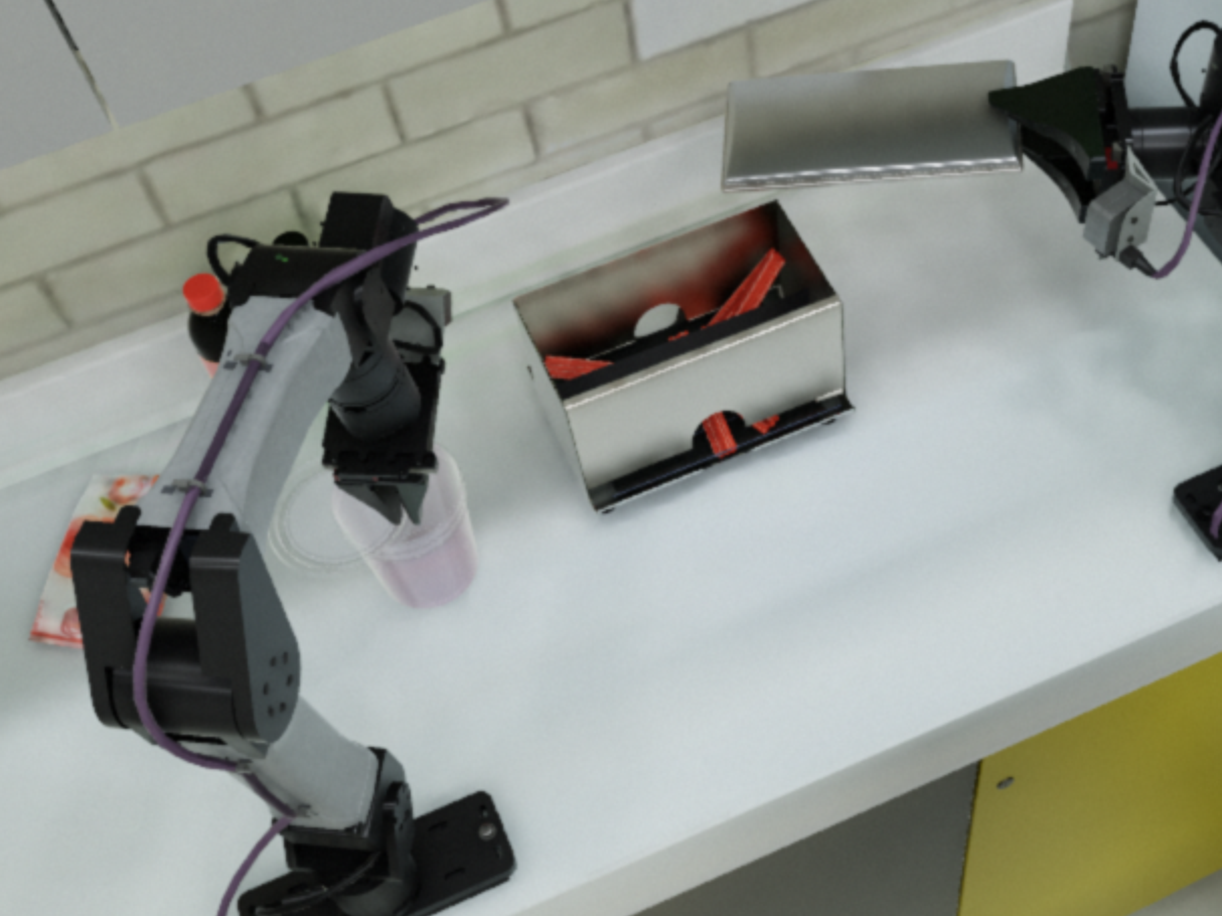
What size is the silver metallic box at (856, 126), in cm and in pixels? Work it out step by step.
Physical span ≈ 22.6 cm
Edge pixels: (725, 136), (1007, 116)
Span in the image = √((1007 - 725)² + (136 - 116)²) = 283 px
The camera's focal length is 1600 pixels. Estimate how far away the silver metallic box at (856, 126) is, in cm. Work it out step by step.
Depth = focal length · physical span / span in the image = 1600 · 22.6 / 283 = 127.8 cm
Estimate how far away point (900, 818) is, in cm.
140.5
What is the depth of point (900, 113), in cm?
128.2
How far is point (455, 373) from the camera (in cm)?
147.2
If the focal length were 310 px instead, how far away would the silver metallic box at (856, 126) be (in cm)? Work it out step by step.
Depth = focal length · physical span / span in the image = 310 · 22.6 / 283 = 24.8 cm
